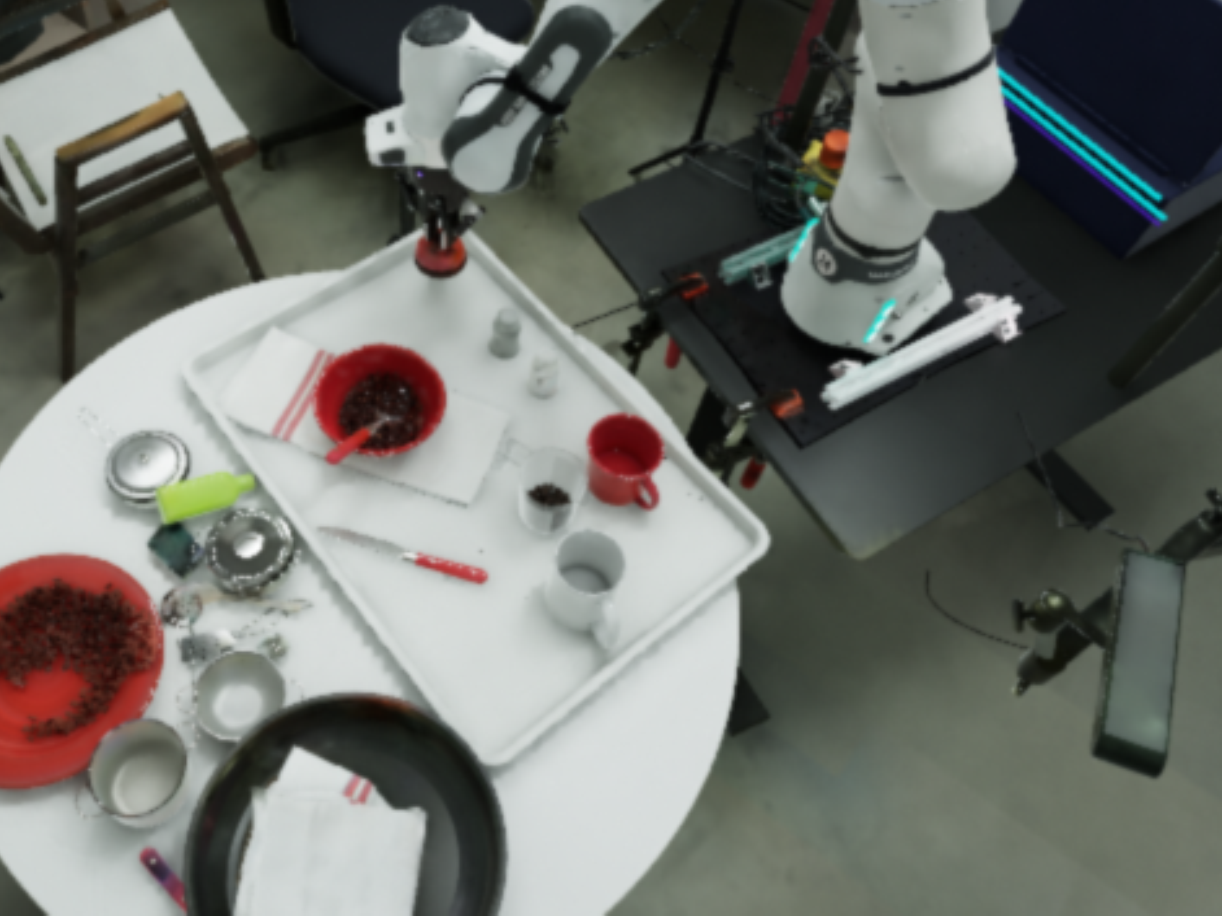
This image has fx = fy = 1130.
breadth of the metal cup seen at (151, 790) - 0.10 m
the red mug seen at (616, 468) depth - 1.41 m
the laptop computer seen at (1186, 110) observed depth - 1.44 m
